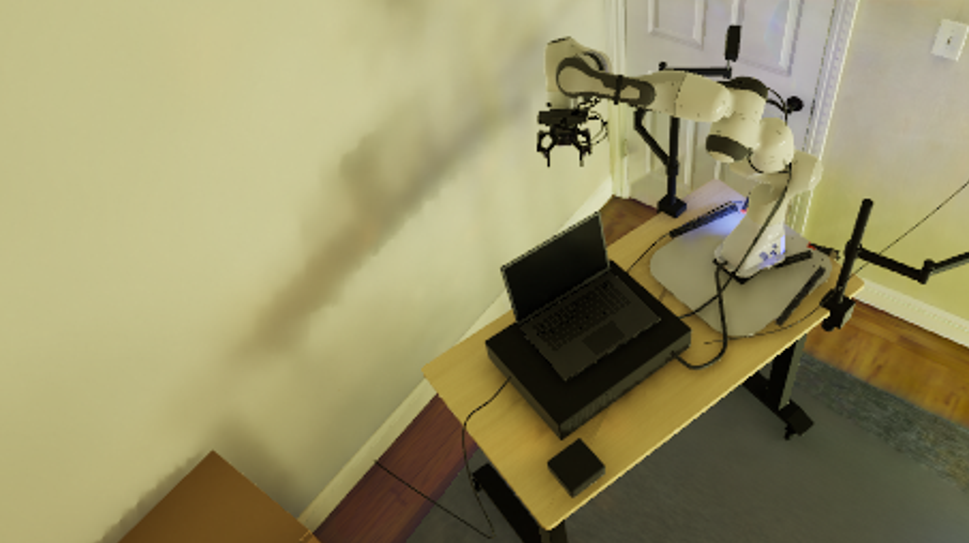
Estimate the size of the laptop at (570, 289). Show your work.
Real size ≈ 36.2 cm
Edges: (543, 242), (608, 354)
Size in pixels = √((608 - 543)² + (354 - 242)²) = 129 px
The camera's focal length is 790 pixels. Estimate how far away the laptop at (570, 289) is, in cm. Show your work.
Distance = focal length × real size / size in pixels = 790 × 36.2 / 129 = 221.7 cm
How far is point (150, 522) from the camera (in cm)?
221.4
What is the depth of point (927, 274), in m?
2.033
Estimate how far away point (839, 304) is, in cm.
230.4
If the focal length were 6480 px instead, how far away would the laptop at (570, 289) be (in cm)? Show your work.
Distance = focal length × real size / size in pixels = 6480 × 36.2 / 129 = 1818.4 cm
